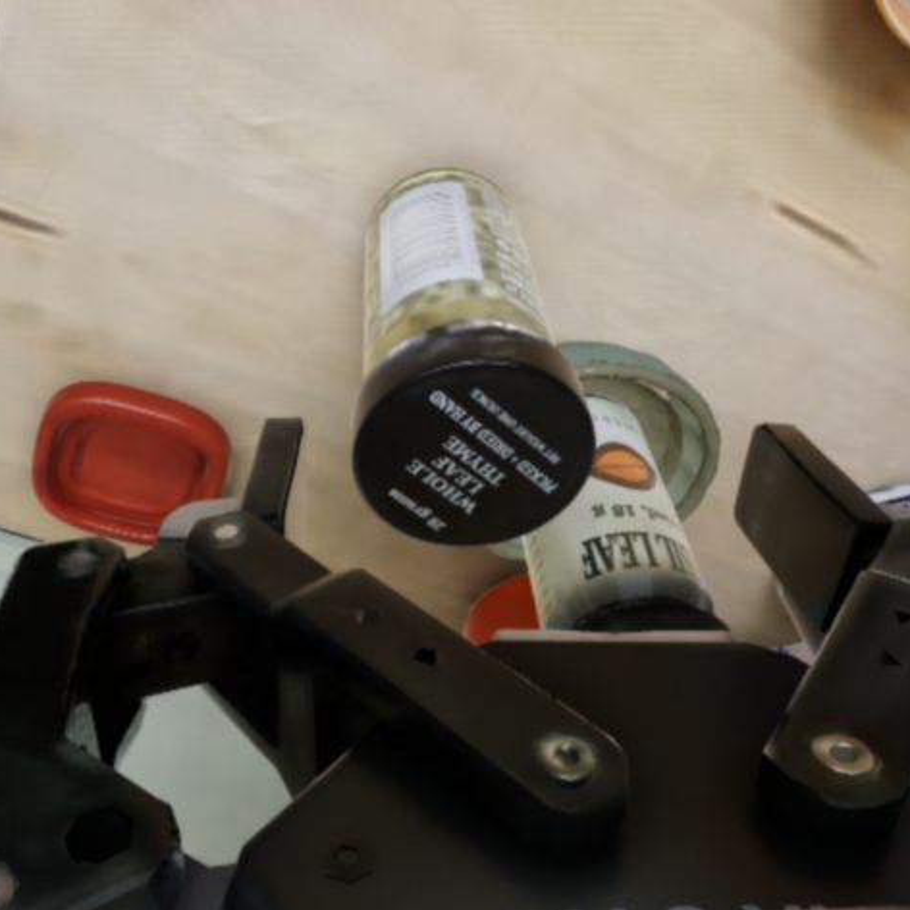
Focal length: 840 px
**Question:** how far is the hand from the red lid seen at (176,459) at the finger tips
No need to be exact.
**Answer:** 17 cm.

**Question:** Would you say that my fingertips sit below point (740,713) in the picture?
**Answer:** No.

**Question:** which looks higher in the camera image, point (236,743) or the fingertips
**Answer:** The fingertips.

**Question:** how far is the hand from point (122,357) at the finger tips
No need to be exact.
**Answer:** 16 cm.

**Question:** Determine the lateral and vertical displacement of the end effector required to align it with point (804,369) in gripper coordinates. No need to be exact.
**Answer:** Right: 12 cm, down: 3 cm.

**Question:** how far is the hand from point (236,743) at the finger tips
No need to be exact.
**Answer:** 22 cm.

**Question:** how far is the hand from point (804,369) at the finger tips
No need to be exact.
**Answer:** 17 cm.

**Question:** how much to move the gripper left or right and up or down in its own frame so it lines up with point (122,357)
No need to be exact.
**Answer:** Left: 11 cm, down: 2 cm.

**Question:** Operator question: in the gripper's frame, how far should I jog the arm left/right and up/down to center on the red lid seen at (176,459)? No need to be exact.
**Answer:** Left: 10 cm, down: 6 cm.

